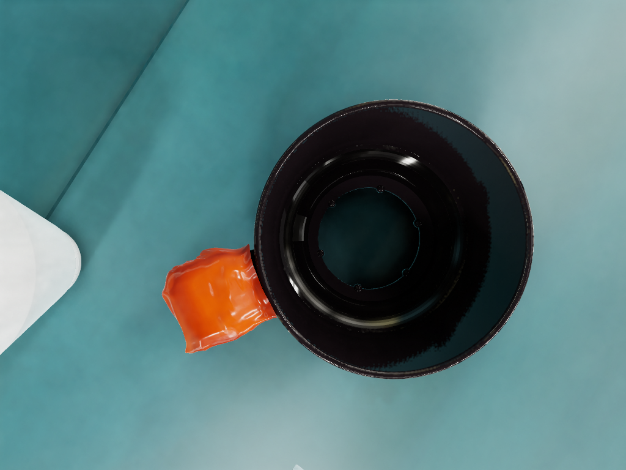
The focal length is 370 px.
<question>Which object has the greater depth, the black container at x=392, y=334 or the spot at pixel x=87, y=467?</question>
<answer>The spot at pixel x=87, y=467 is the more distant one.</answer>
<question>What's the distance from my viewpoint to the spot at pixel x=233, y=1 (mm)?</question>
<answer>Roughly 163 millimetres.</answer>
<question>Distance of the spot at pixel x=343, y=298 from the lens (mm)?</question>
<answer>135 millimetres from the camera.</answer>
<question>how far is it the spot at pixel x=343, y=298 to the black container at x=392, y=334
(Unit: mm)</question>
<answer>Just about 21 millimetres.</answer>
<question>Camera-to-spot at pixel x=293, y=75 range (mm)?</question>
<answer>163 millimetres, roughly.</answer>
<question>The spot at pixel x=608, y=167 is how far from the camera (mm)?</question>
<answer>It's about 162 millimetres away.</answer>
